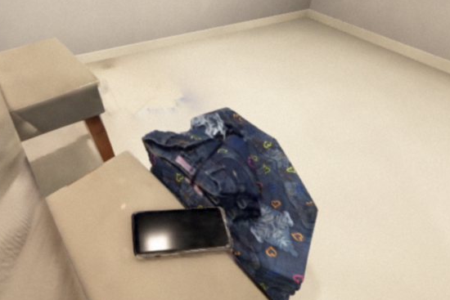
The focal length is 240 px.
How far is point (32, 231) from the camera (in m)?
0.345
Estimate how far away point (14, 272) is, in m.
0.268
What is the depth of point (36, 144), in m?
1.314
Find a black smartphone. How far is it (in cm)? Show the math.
Pixel: (199, 226)
Endpoints: (132, 235), (228, 228)
Apparent size = √((228 - 132)² + (235 - 228)²) = 96 px
Real size ≈ 15.5 cm
Depth = focal length · real size / apparent size = 240 · 15.5 / 96 = 38.8 cm
